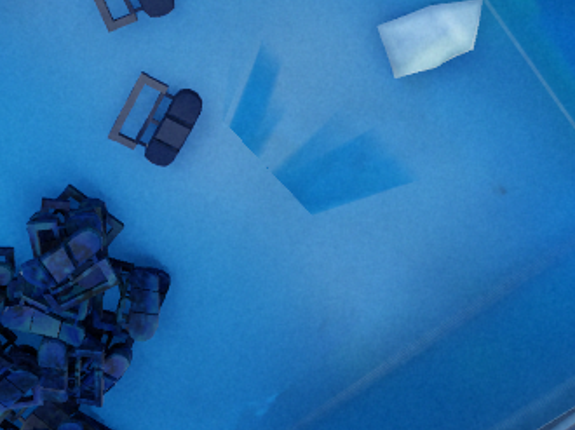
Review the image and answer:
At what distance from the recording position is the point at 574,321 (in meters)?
0.287

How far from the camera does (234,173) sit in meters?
0.260

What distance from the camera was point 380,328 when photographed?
304mm

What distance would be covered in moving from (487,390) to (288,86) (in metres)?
0.135

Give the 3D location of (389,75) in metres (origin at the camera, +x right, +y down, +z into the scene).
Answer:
(0.034, -0.047, 0.252)

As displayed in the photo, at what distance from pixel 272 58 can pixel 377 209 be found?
2.78 inches

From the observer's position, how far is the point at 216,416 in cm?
31.3

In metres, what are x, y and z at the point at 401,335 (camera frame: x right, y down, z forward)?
(0.044, 0.046, 0.308)

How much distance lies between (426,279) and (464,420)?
0.051m

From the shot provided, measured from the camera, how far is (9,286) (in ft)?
0.846

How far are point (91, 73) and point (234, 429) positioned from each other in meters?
0.163

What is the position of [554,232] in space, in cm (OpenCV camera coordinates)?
(9.8, 0.5, 29.5)

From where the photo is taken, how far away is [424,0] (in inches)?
9.50

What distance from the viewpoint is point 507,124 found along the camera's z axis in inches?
10.59

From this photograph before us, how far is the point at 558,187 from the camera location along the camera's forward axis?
11.23 inches

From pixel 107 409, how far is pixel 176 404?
1.11 inches

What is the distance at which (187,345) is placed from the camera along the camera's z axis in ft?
0.963
